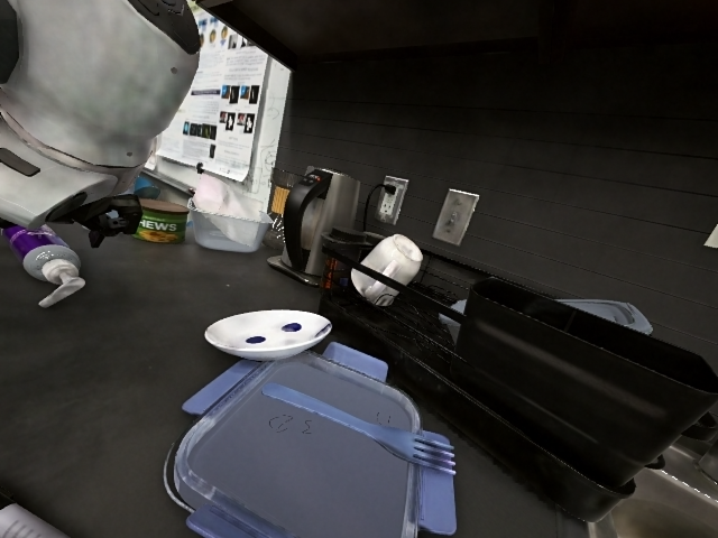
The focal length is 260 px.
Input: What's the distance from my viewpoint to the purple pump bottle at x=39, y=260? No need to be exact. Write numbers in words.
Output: thirty-one centimetres
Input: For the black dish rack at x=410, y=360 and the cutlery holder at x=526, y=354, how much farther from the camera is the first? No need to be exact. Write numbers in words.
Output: eight centimetres
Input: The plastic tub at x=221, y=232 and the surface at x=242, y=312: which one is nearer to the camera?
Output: the surface at x=242, y=312
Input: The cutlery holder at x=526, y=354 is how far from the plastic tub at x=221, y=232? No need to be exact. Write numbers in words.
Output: fifty-nine centimetres
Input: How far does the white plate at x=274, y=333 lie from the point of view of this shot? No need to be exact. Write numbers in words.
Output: thirty-three centimetres
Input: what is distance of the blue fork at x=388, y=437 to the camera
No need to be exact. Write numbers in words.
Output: twenty-two centimetres
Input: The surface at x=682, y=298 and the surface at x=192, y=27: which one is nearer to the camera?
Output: the surface at x=192, y=27
